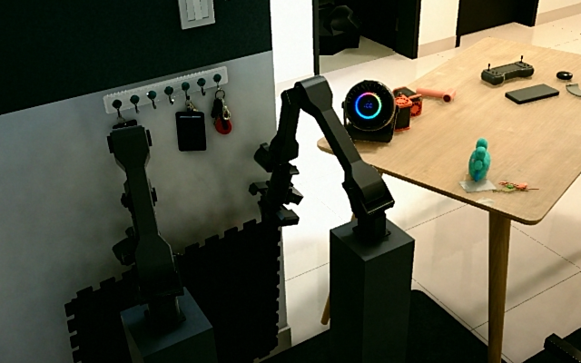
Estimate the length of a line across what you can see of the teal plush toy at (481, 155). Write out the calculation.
Actual size ~ 10.7 cm
Edge pixels: (474, 178), (487, 140)
Size in the image = sqrt((487 - 474)**2 + (178 - 140)**2) = 40 px
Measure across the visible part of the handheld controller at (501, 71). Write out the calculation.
Actual size ~ 19.1 cm
Edge pixels: (481, 77), (529, 65)
Size in the image = sqrt((529 - 481)**2 + (77 - 65)**2) = 49 px
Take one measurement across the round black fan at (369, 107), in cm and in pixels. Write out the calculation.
Actual size ~ 18.9 cm
Edge pixels: (367, 141), (372, 79)
Size in the image = sqrt((372 - 367)**2 + (141 - 79)**2) = 62 px
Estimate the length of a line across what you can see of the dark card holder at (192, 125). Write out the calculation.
Actual size ~ 7.2 cm
Edge pixels: (177, 127), (205, 124)
Size in the image = sqrt((205 - 177)**2 + (127 - 124)**2) = 28 px
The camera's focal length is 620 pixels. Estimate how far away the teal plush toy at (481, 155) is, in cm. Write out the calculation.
Depth = focal length * actual size / size in the image = 620 * 10.7 / 40 = 165.8 cm
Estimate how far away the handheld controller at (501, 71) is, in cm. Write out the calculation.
Depth = focal length * actual size / size in the image = 620 * 19.1 / 49 = 241.7 cm
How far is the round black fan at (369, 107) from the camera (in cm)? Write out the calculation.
Depth = focal length * actual size / size in the image = 620 * 18.9 / 62 = 189.0 cm
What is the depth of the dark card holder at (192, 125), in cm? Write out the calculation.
Depth = focal length * actual size / size in the image = 620 * 7.2 / 28 = 159.4 cm
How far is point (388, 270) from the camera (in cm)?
138.8
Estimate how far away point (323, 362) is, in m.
2.134
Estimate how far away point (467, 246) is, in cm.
265.7
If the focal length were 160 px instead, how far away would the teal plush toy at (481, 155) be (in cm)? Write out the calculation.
Depth = focal length * actual size / size in the image = 160 * 10.7 / 40 = 42.8 cm
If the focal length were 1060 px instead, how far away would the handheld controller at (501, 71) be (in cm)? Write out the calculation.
Depth = focal length * actual size / size in the image = 1060 * 19.1 / 49 = 413.2 cm
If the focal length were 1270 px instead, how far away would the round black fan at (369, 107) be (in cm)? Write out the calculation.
Depth = focal length * actual size / size in the image = 1270 * 18.9 / 62 = 387.1 cm
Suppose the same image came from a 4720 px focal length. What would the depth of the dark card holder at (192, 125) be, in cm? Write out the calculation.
Depth = focal length * actual size / size in the image = 4720 * 7.2 / 28 = 1213.7 cm
